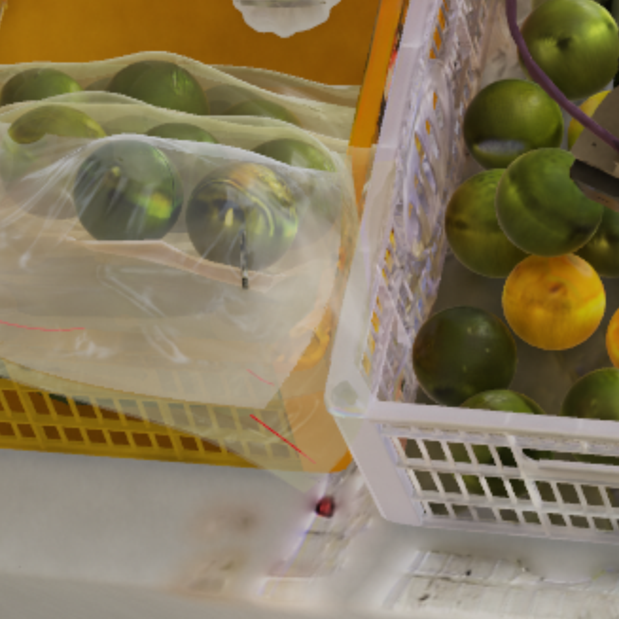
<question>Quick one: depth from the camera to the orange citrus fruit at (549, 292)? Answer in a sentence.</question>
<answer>It's roughly 10.9 feet from the lens.</answer>
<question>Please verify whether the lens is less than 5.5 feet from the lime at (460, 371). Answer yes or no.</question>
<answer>no</answer>
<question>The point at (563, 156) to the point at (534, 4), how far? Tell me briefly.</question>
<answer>0.7 feet</answer>
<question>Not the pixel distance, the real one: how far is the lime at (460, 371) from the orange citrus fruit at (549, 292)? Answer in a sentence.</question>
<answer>My estimate is 0.2 feet.</answer>
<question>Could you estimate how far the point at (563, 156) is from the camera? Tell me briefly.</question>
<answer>Roughly 10.9 feet.</answer>
